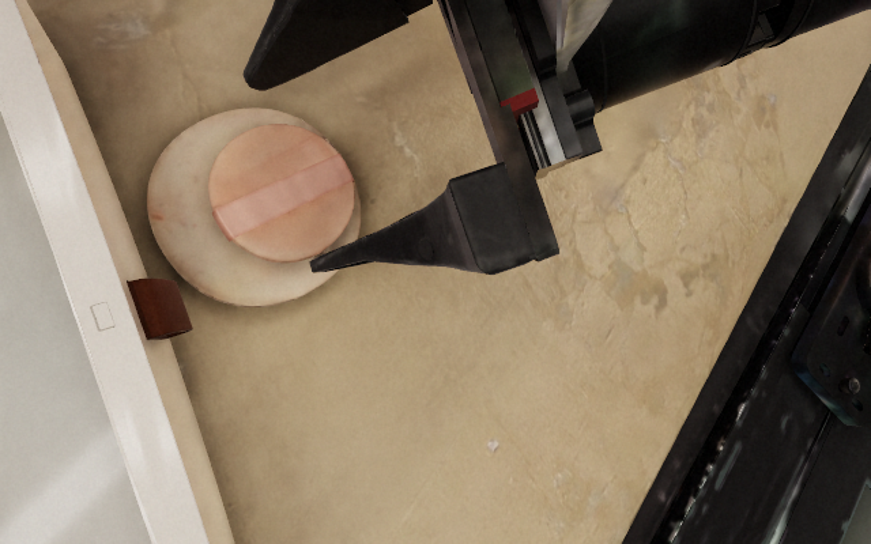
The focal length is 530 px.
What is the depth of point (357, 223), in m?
0.25
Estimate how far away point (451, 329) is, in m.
0.27
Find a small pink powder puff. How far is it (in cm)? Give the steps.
Position in the image: (306, 211)
Endpoints: (215, 160), (346, 226)
Span in the image = sqrt((346 - 215)**2 + (226 - 160)**2) = 147 px
Real span ~ 6.0 cm
Distance = focal length * real span / span in the image = 530 * 6.0 / 147 = 21.6 cm
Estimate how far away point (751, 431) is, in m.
0.33
